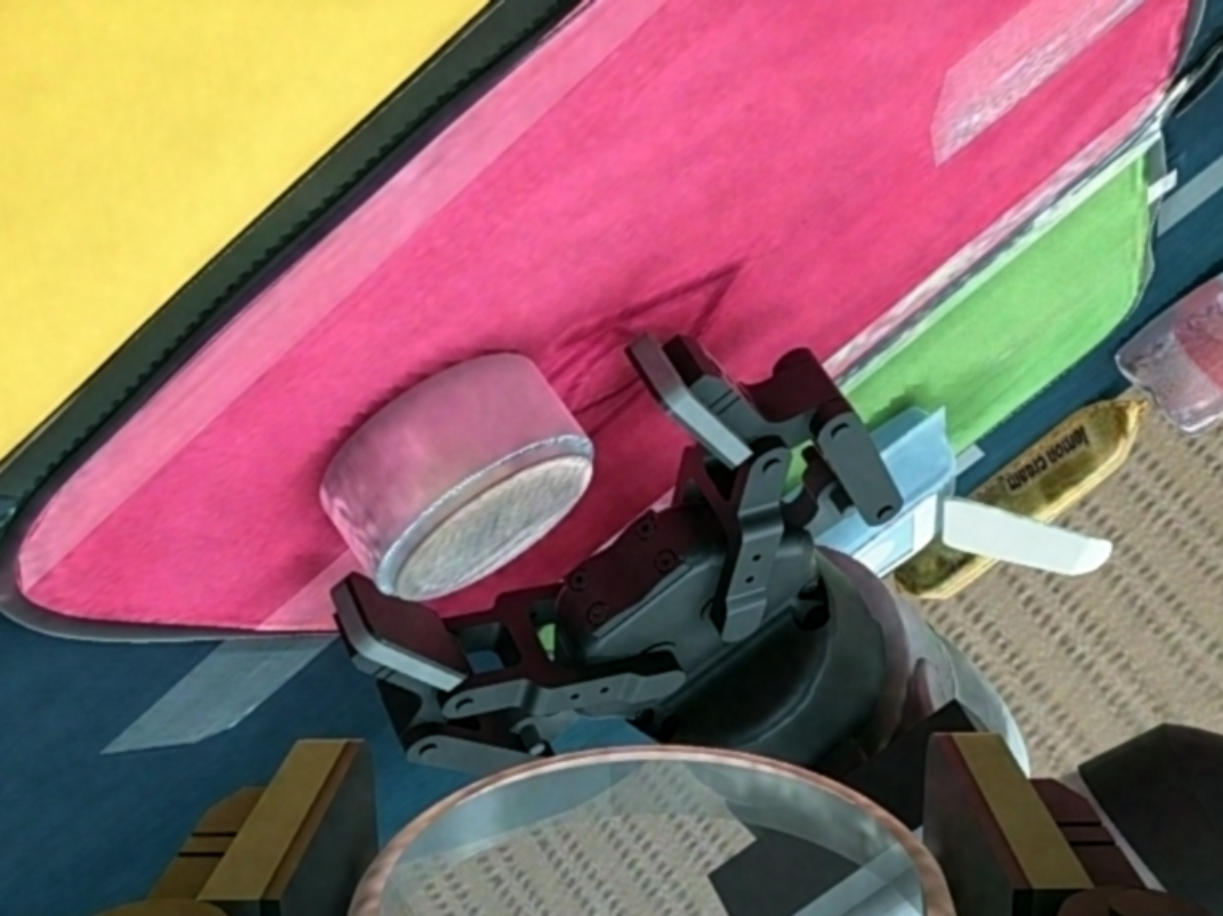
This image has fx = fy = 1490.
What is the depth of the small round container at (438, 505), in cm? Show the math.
True size: about 5.6 cm
Edge pixels: (352, 551), (561, 402)
Size in the image = sqrt((561 - 352)^2 + (551 - 402)^2) = 257 px
Distance = focal length * true size / size in the image = 1490 * 5.6 / 257 = 32.5 cm
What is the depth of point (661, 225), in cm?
32.5
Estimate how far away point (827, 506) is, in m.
0.405
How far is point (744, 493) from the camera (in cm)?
36.8
